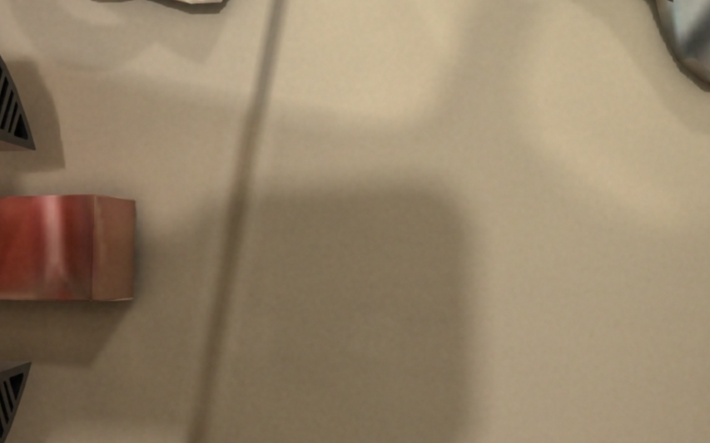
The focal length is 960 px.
### What's the extra depth of the spot at (85,208) beyond the spot at (665,16)?
Options: 5 cm | 3 cm | 8 cm
3 cm

### Give me the direct distance from the spot at (98,253) to the spot at (85,208).
Options: 2 cm | 1 cm
1 cm

### Find the depth of the spot at (10,139).
Options: 25 cm | 17 cm | 11 cm | 7 cm
17 cm

### Guess how far the spot at (49,216) is from the lens.
Options: 18 cm | 11 cm
18 cm

